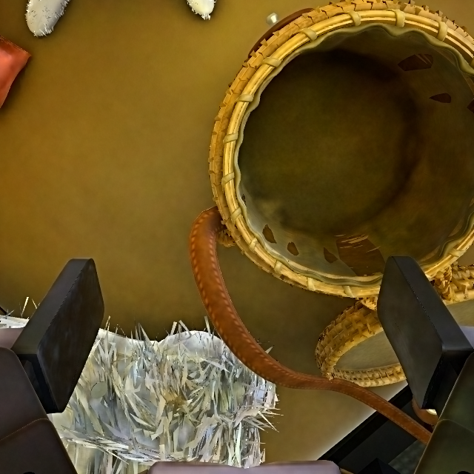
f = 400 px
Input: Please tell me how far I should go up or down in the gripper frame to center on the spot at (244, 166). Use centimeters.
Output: Shift 2.1 cm down.
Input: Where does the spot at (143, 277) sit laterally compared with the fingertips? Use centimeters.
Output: About 7.5 cm to the left, I think.
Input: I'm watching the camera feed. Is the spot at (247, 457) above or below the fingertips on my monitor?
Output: In the image, the spot at (247, 457) is below the fingertips.
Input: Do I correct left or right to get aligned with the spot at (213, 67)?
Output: Left, no doubt.
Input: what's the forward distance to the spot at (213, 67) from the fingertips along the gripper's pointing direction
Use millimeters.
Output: 174 mm from the fingertips.
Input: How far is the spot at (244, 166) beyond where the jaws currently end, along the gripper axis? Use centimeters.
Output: About 14.7 cm, forward only.
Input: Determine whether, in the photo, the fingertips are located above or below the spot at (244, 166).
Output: In the photo, the fingertips are below the spot at (244, 166).
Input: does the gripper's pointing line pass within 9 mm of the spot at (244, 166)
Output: No.
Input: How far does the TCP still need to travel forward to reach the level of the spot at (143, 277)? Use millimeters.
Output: That'd be 145 mm.
